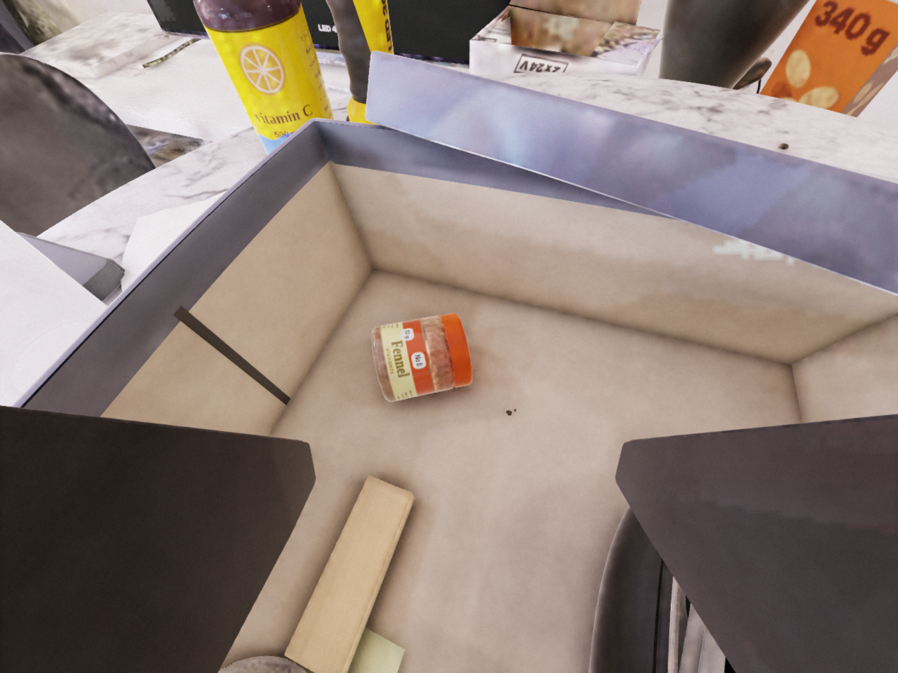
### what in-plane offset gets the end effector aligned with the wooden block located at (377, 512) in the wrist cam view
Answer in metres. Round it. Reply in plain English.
0.04 m left and 0.09 m down to line up with the wooden block.

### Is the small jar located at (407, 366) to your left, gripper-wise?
yes

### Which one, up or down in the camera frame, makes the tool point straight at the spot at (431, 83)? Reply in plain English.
Direction: up.

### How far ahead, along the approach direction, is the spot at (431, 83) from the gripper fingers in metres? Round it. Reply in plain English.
Looks like 0.12 m.

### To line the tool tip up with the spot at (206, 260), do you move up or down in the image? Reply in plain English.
It has to go up to point at the spot at (206, 260).

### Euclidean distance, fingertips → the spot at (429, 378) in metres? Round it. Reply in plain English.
Distance is 0.11 m.

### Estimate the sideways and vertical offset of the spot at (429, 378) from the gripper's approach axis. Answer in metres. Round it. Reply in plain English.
To line the gripper up with the spot at (429, 378) in its own frame, it should move 0.01 m left and 0.04 m down.

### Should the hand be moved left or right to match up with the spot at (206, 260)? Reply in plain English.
Hmm, left.

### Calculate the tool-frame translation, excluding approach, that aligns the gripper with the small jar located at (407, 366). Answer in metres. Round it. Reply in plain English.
To line the gripper up with the small jar located at (407, 366) in its own frame, it should move 0.03 m left and 0.03 m down.

